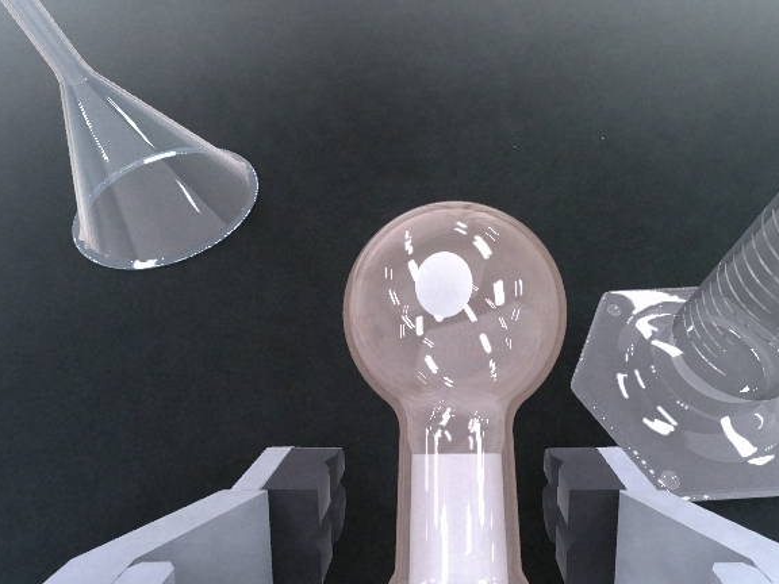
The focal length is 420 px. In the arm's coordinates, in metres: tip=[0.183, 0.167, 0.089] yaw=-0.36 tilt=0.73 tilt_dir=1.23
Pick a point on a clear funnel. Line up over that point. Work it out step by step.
Clear funnel: at (141, 187)
Going straight down, the gripper lands at: (444, 480)
Offset right in the picture ≈ -0.095 m
Offset up in the picture ≈ 0.082 m
Picture right, in the arm's axes = (cos(yaw), sin(yaw)) = (cos(-0.36), sin(-0.36)) = (0.936, -0.352)
Picture up, in the arm's axes = (-sin(yaw), cos(yaw)) = (0.352, 0.936)
Move = offset right × picture right + offset up × picture up = -0.095 × (0.936, -0.352) + 0.082 × (0.352, 0.936) = (-0.060, 0.110) m
Target = tip + move = (0.183, 0.167) + (-0.060, 0.110) = (0.123, 0.277) m
Distance to move = √((-0.060)² + 0.110²) = 0.125 m
Lined up before moving (within 0.02 m)? 0.125 ≥ 0.02, so no
